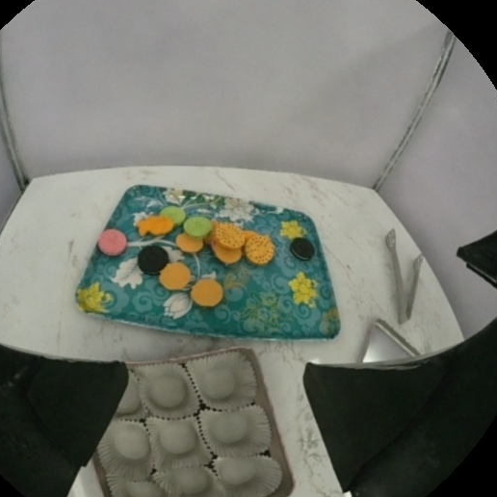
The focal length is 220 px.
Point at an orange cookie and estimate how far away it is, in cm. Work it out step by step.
Pixel: (212, 297)
Endpoints: (190, 292), (222, 292)
Span in the image = 222 − 190 = 32 px
Physical span ≈ 4.2 cm
Depth = focal length × physical span / span in the image = 220 × 4.2 / 32 = 28.9 cm
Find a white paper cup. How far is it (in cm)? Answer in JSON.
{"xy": [255, 434], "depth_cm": 18.1}
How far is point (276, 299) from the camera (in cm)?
30.8
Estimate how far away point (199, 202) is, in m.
0.41
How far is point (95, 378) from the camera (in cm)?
6.2
